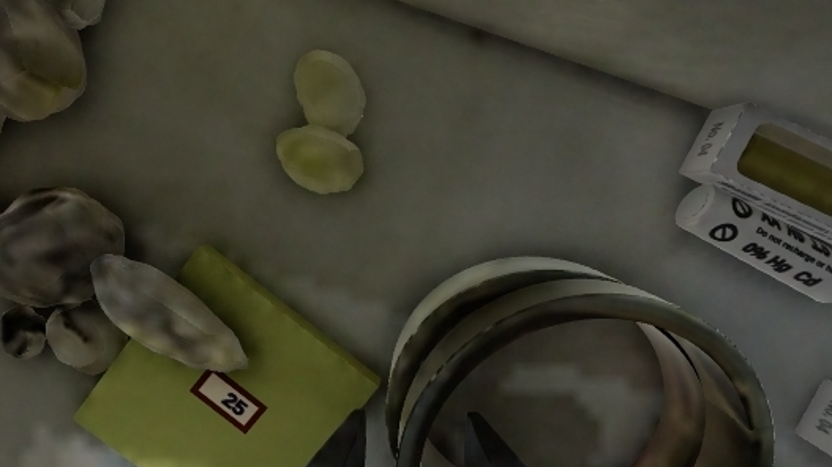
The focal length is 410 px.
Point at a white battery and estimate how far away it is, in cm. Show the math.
Position in the image: (736, 221)
Edge pixels: (757, 268), (782, 222)
Size in the image = √((782 - 757)² + (268 - 222)²) = 52 px
Actual size ≈ 1.4 cm
Distance from the camera = focal length × actual size / size in the image = 410 × 1.4 / 52 = 11.0 cm
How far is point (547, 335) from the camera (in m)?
0.135
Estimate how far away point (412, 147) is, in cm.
12.8
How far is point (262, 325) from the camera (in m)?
0.130
